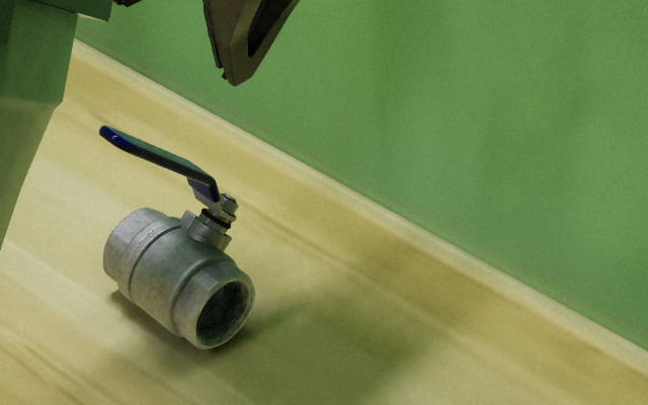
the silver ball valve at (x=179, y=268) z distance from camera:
71.5 cm
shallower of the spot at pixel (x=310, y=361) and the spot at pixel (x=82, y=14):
the spot at pixel (x=82, y=14)
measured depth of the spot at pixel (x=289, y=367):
72.9 cm
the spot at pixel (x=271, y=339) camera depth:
74.4 cm
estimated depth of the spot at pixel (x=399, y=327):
75.9 cm
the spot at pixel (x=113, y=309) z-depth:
75.1 cm
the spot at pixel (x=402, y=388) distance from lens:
72.5 cm
